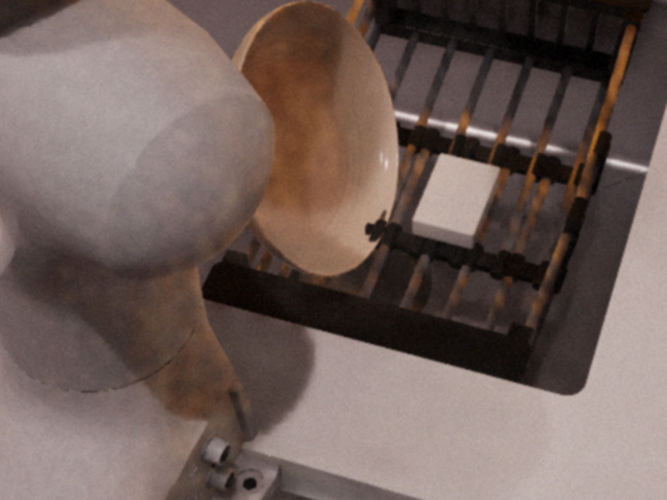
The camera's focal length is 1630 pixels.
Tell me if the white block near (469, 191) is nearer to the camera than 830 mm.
Nope
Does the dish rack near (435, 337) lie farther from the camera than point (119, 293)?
Yep
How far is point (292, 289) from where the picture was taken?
1052 mm
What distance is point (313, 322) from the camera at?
1035 mm
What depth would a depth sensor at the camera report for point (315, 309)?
1041 mm
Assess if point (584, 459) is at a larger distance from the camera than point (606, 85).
Nope
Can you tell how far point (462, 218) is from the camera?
1152 mm
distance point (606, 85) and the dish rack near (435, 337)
321 mm
